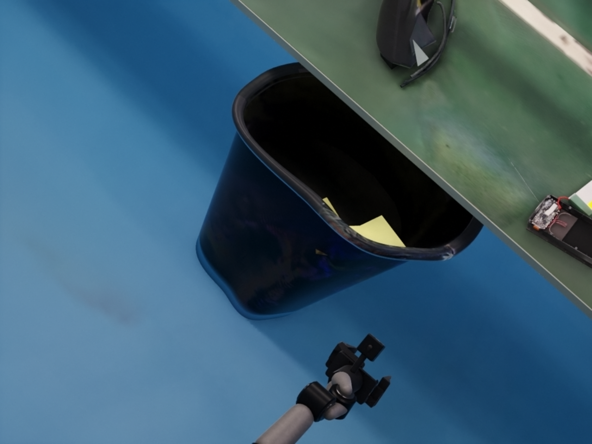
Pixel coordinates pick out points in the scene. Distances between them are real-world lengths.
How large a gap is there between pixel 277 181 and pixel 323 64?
0.289m

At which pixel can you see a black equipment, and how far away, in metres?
(400, 34), 4.362 metres

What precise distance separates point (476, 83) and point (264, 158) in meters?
0.477

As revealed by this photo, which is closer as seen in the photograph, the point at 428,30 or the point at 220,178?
the point at 428,30

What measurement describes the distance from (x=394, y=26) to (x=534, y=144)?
14.84 inches

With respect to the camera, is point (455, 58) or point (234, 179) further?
point (234, 179)

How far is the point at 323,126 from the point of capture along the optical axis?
483.9 centimetres

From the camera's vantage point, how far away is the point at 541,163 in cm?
429.7

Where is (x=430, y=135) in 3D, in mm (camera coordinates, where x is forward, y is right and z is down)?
(4336, 275, -176)

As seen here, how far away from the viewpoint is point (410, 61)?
14.427 feet

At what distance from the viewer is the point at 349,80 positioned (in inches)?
173.61

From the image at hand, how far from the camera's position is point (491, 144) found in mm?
4322

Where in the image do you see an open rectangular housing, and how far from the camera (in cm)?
[558, 218], 421.0 cm

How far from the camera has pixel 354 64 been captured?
14.538 ft

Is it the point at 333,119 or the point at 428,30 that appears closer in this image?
the point at 428,30

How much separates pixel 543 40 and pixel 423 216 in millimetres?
492

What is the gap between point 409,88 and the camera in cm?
439.8

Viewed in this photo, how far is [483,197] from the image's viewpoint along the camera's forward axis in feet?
13.967

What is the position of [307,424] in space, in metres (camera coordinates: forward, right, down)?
(4.172, 0.023, 0.399)
